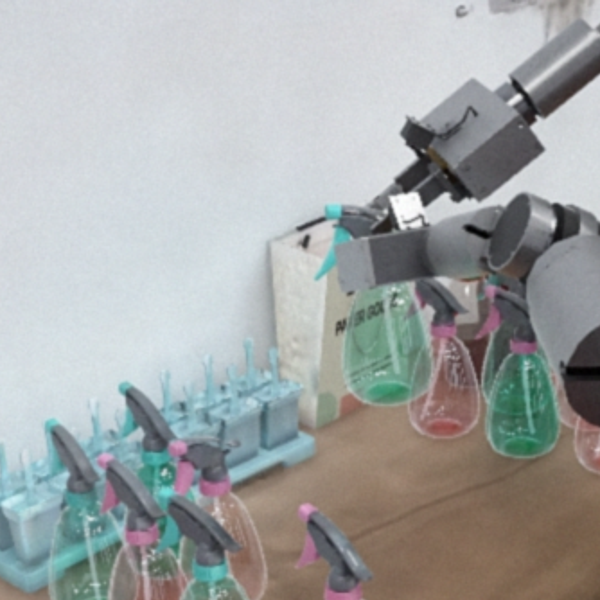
**Question:** Q: distance between the light blue popsicle mold seen at (291, 450) and the green spray bottle seen at (525, 390)? Answer in centimetres. Return JSON.
**Answer:** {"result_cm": 28}

**Question:** For the green spray bottle seen at (525, 390), is its width over 6 cm? Return JSON.
**Answer:** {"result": true}

**Question:** length the green spray bottle seen at (525, 390) please
Answer in centimetres. Return JSON.
**Answer:** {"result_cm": 12}

**Question:** What's the depth of the green spray bottle seen at (525, 390) in this frame? Answer in centimetres. Return JSON.
**Answer:** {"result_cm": 168}

**Question:** Work out how far the light blue popsicle mold seen at (291, 450) is from the camera's viewpoint. Answer in centimetres. Return JSON.
**Answer:** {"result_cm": 172}

